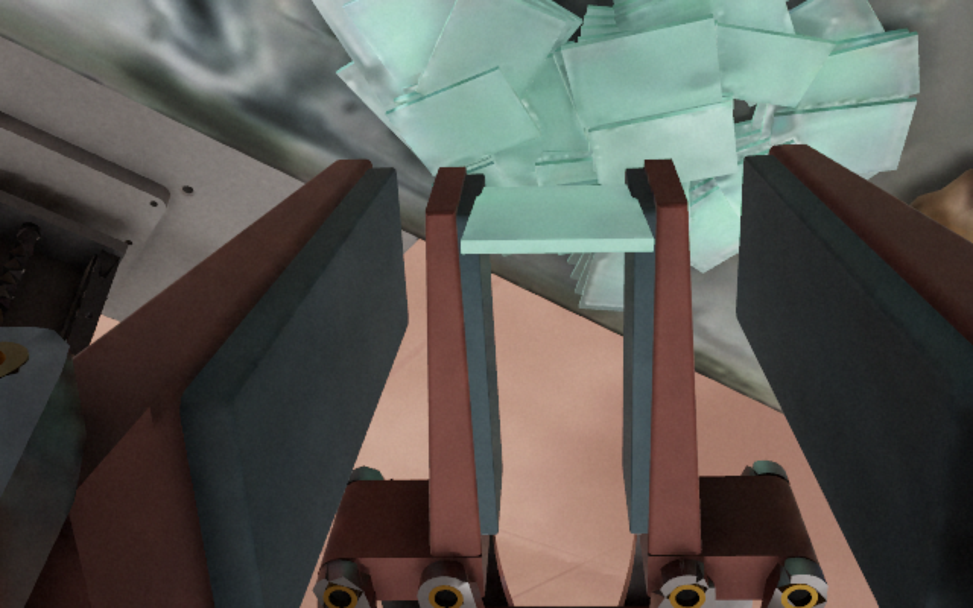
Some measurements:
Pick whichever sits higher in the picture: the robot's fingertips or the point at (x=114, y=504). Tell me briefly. The robot's fingertips are higher in the picture.
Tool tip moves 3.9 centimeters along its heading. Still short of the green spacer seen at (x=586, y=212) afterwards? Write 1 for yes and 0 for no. 0
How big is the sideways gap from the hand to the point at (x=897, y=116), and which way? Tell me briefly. Around 8.3 centimeters to the right.
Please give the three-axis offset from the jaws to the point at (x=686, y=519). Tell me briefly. 2.2 centimeters to the right, 5.7 centimeters down and 3.0 centimeters forward to reach the point at (x=686, y=519).
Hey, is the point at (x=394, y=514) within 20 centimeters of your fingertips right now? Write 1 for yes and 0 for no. 1
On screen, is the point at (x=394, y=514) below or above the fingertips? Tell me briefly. The point at (x=394, y=514) appears below the fingertips in the shot.
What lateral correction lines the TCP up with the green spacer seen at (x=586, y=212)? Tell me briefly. Roughly 0.3 centimeters to the right.
